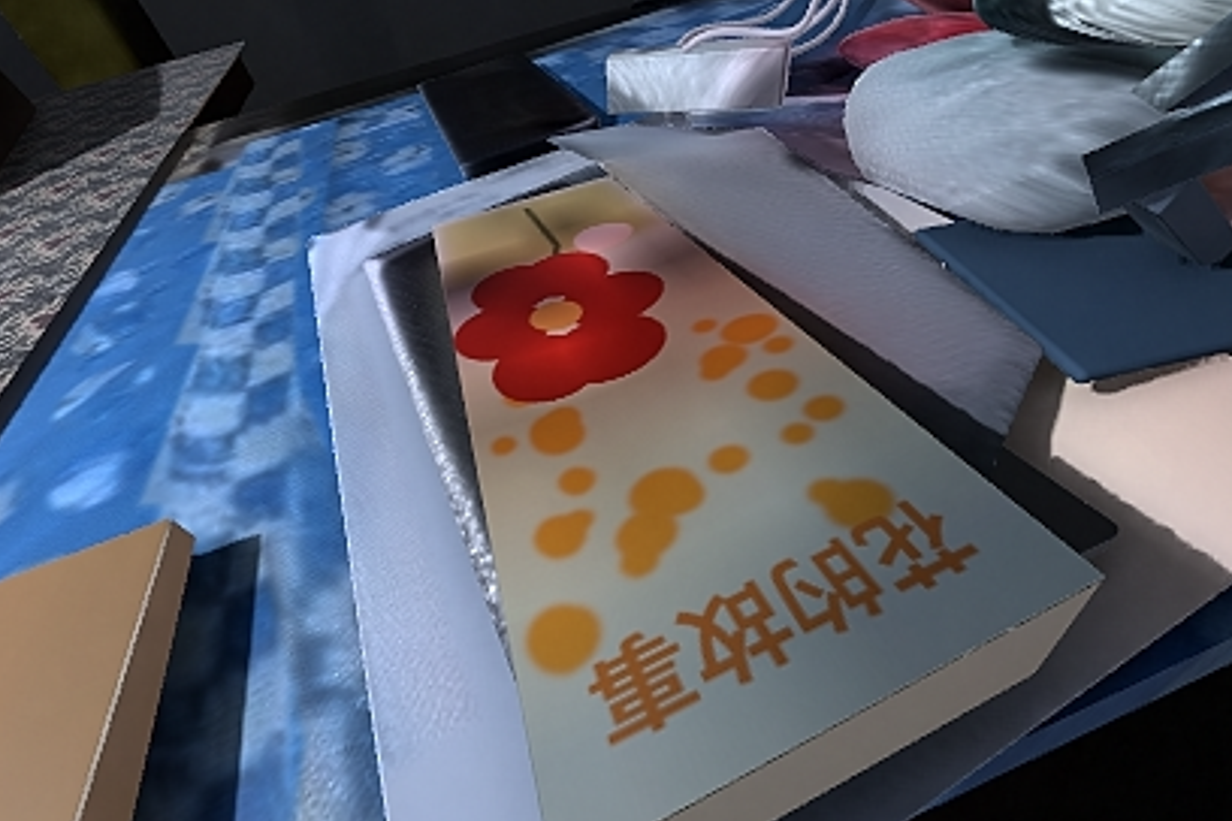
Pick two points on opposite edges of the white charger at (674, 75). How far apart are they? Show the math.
Real span ≈ 7.7 cm
Opposite edges: (607, 79), (787, 71)
Span in the image = √((787 − 607)² + (79 − 71)²) = 180 px
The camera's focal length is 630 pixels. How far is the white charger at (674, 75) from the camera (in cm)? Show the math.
Distance from the camera = focal length × real span / span in the image = 630 × 7.7 / 180 = 26.9 cm
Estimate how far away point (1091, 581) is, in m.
0.079
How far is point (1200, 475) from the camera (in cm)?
12.8
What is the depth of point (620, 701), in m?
0.080
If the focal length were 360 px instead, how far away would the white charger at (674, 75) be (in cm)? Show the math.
Distance from the camera = focal length × real span / span in the image = 360 × 7.7 / 180 = 15.4 cm
